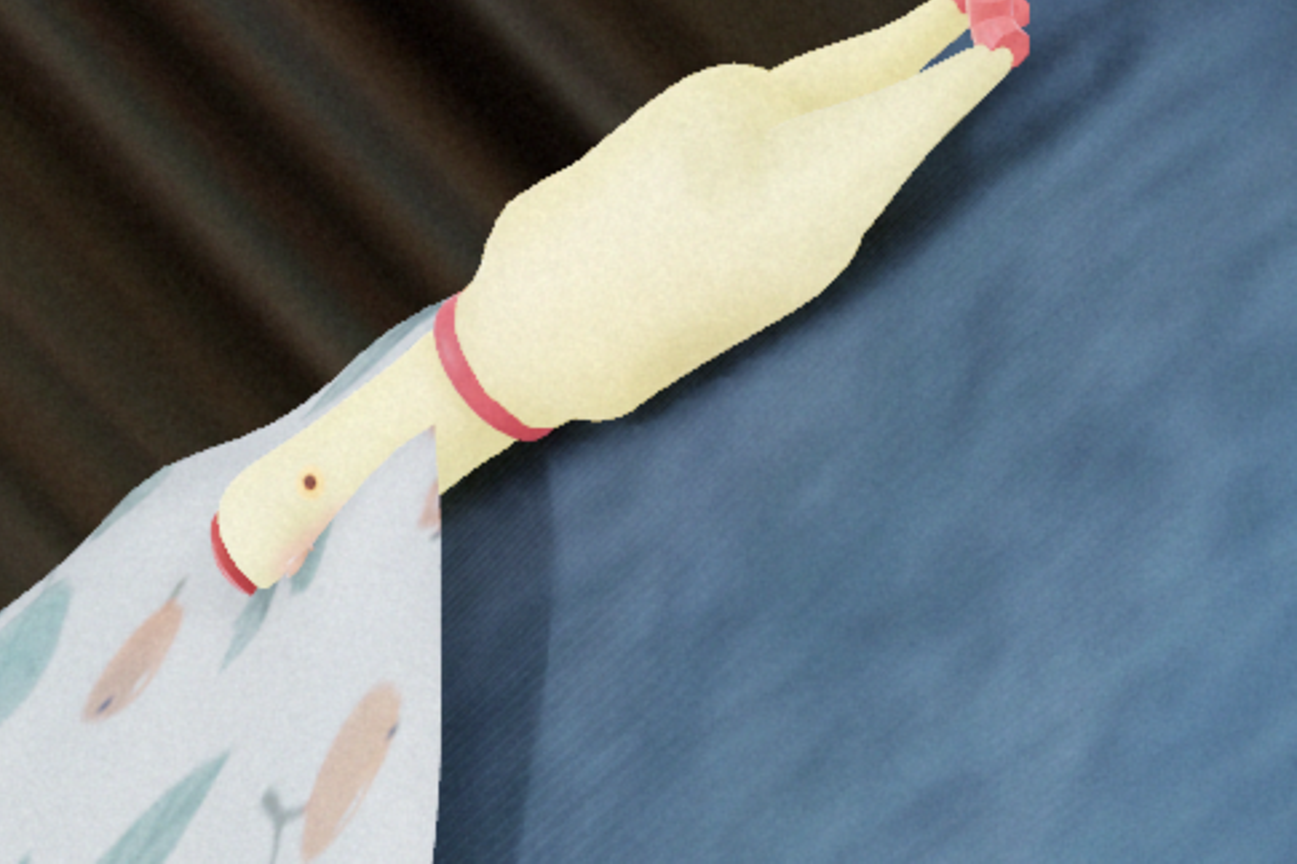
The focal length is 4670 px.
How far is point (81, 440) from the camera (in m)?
1.027
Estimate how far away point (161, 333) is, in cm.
101.2
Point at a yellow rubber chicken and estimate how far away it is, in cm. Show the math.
Position in the image: (600, 284)
Edges: (561, 171), (693, 369)
Size in pixels = √((693 - 561)² + (369 - 171)²) = 238 px
True size ≈ 3.3 cm
Distance from the camera = focal length · true size / size in pixels = 4670 · 3.3 / 238 = 64.8 cm
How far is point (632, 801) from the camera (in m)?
0.561
